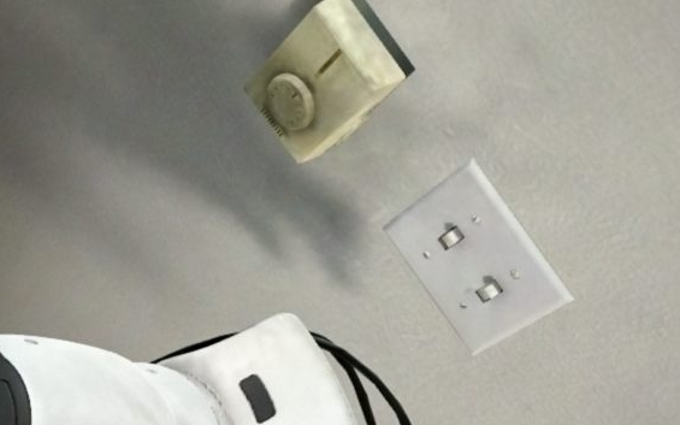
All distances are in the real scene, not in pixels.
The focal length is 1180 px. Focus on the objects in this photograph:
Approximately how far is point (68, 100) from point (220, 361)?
628 millimetres

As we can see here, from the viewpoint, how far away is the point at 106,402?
16.37 inches

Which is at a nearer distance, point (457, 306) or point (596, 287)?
point (596, 287)

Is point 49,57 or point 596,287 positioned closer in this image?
point 596,287

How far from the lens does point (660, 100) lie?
67.9 centimetres

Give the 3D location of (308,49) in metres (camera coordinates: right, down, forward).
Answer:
(-0.021, -0.108, 0.790)

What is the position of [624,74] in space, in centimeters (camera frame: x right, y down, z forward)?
(16.4, -8.0, 68.7)

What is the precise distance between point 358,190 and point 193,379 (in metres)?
0.39

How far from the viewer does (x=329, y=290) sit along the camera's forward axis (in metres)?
0.95

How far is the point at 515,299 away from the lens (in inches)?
31.98

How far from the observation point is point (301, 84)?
0.81 m

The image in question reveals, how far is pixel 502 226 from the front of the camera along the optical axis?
0.79 m

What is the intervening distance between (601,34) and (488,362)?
281mm

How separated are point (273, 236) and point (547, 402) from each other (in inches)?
10.45

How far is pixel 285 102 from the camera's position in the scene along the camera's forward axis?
0.82 m

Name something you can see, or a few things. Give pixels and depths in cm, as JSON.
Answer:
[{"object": "light switch plate", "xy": [495, 258], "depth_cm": 80.9}, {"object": "thermostat dial", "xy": [294, 101], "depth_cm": 81.1}]

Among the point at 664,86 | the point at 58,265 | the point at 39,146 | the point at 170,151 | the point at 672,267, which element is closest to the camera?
the point at 664,86

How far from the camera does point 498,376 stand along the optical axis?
0.86 meters
